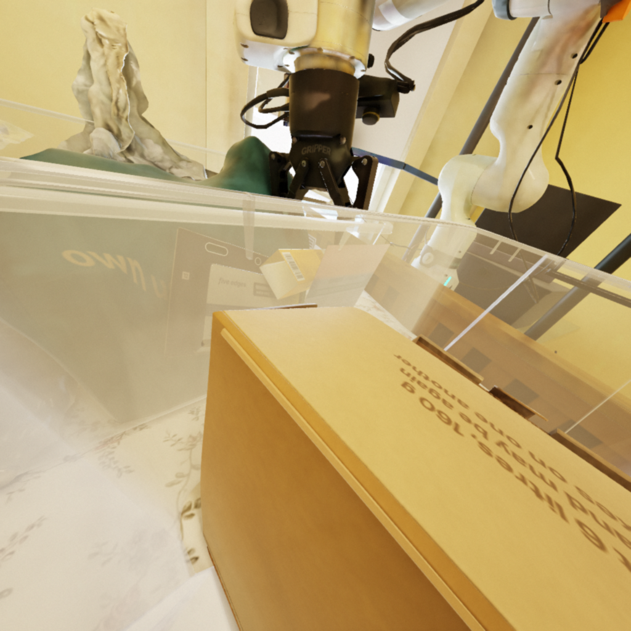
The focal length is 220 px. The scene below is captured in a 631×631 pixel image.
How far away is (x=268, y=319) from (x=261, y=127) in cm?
42.9

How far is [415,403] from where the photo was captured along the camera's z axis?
0.067 meters

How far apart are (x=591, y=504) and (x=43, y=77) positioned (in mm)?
1271

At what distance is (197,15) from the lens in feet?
2.206

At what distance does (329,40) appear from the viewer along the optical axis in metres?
0.187

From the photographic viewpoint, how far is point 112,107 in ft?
0.973

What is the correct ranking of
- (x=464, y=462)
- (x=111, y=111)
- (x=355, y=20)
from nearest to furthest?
(x=464, y=462) → (x=355, y=20) → (x=111, y=111)

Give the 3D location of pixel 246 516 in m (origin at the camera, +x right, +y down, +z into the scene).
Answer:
(-0.026, 0.076, 0.082)

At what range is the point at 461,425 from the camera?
0.220 ft

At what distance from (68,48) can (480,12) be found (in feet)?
5.224

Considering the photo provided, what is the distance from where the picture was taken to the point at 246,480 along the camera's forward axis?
75 mm

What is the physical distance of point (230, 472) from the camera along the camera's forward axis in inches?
3.32

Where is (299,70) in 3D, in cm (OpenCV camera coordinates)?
(-1.6, -24.3, 21.5)

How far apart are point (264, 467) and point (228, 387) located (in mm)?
26

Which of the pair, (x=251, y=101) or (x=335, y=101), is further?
(x=251, y=101)

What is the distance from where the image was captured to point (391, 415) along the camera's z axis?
5.7 centimetres

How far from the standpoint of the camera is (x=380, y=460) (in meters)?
0.043

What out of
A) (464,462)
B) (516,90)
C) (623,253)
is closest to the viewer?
(464,462)

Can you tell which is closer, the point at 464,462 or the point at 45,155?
the point at 464,462

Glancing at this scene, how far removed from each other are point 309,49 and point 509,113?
0.547 meters

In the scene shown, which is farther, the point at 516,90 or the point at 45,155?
the point at 516,90

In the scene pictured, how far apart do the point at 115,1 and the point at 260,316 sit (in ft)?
3.787

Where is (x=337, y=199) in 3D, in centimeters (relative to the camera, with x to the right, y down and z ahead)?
(2.7, -14.4, 26.9)
